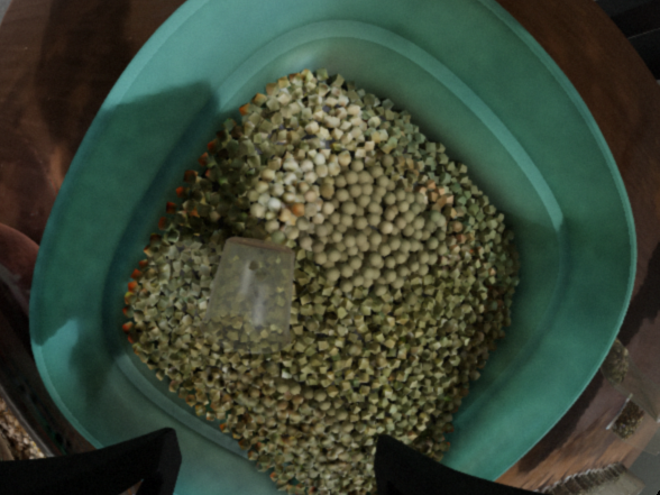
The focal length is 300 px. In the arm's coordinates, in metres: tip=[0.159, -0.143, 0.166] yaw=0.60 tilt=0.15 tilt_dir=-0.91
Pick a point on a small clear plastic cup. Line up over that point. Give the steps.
Small clear plastic cup: pixel (263, 328)
Spot straight below the gripper: (285, 323)
Offset right in the picture ≈ -0.008 m
Offset up in the picture ≈ 0.017 m
Picture right, in the arm's axes = (cos(yaw), sin(yaw)) = (cos(0.60), sin(0.60)) = (0.825, 0.565)
Picture up, in the arm's axes = (-sin(yaw), cos(yaw)) = (-0.565, 0.825)
Move = offset right × picture right + offset up × picture up = -0.008 × (0.825, 0.565) + 0.017 × (-0.565, 0.825) = (-0.016, 0.010) m
Target = tip + move = (0.159, -0.143) + (-0.016, 0.010) = (0.143, -0.133) m
Length of the move = √((-0.016)² + 0.010²) = 0.019 m
Lined up before moving (within 0.02 m)? 0.019 < 0.02, so yes
